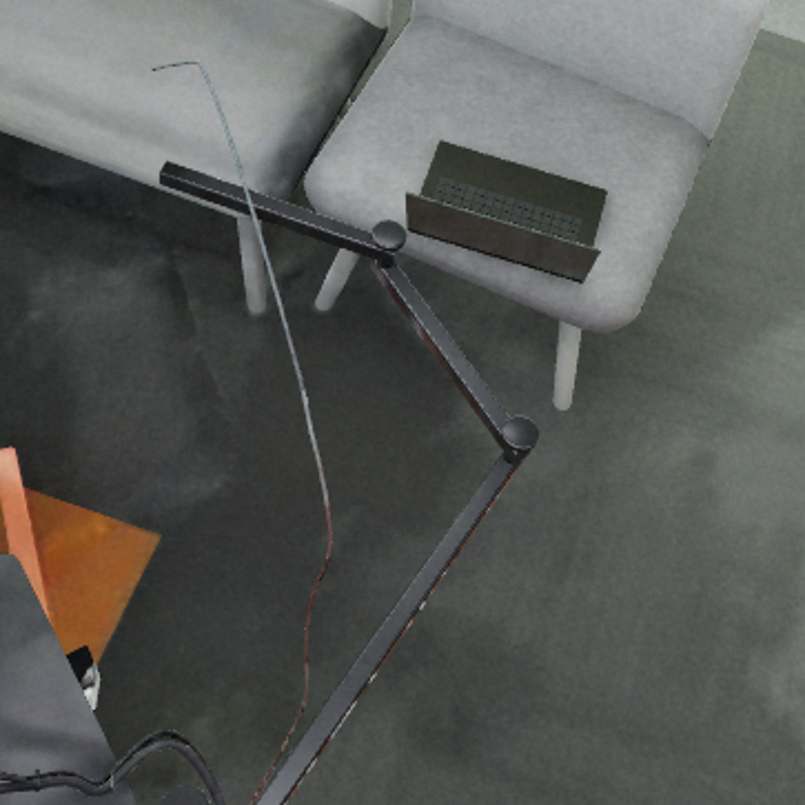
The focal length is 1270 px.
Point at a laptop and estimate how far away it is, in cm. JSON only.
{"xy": [555, 242], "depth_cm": 213.0}
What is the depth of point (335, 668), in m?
2.315
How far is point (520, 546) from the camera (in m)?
2.512
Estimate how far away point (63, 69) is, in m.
2.430
